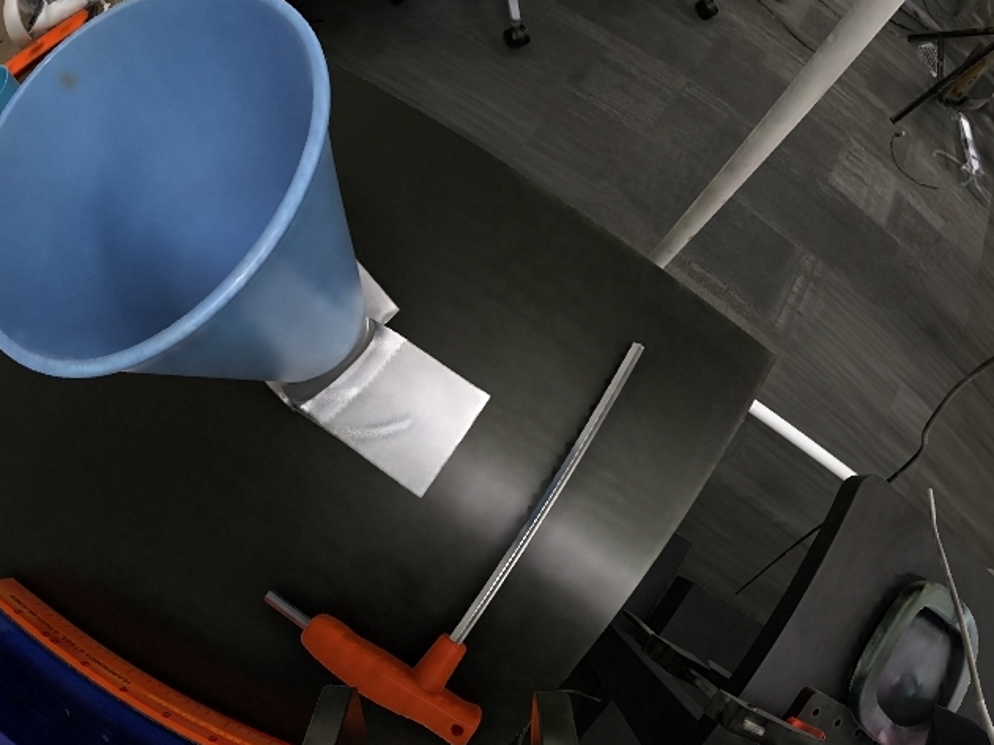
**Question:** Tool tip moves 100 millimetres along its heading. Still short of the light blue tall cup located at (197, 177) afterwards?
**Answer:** no

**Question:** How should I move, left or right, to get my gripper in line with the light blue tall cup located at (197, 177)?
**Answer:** It's left for the light blue tall cup located at (197, 177).

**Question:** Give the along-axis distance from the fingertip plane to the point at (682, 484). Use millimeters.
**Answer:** Approximately 110 millimetres.

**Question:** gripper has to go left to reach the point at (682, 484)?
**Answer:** no

